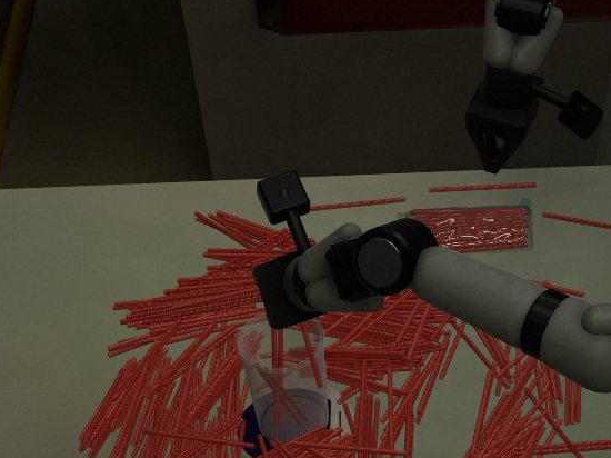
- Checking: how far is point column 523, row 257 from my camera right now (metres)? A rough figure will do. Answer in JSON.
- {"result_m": 3.1}
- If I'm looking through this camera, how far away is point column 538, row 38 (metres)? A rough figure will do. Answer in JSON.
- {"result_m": 3.0}
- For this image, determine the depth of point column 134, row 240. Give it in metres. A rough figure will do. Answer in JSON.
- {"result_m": 3.2}
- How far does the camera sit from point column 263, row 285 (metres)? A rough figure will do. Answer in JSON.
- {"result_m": 2.6}
